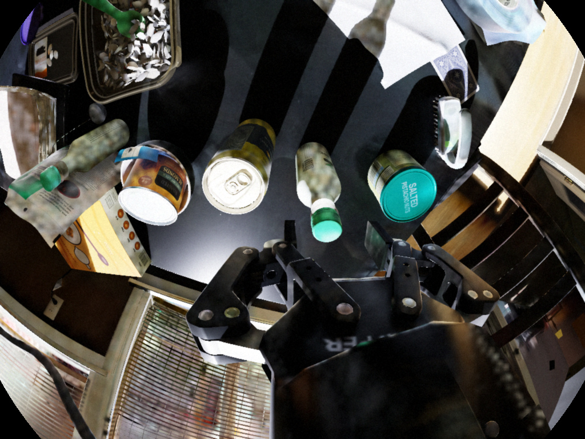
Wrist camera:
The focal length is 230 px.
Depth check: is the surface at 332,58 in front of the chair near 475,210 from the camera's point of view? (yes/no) yes
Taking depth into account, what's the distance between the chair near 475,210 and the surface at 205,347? 0.815 m
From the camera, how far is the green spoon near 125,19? 0.145 m
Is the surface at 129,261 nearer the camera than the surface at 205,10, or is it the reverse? the surface at 205,10
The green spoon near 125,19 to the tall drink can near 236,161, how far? 0.247 m
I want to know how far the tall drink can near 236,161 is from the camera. 0.174 m
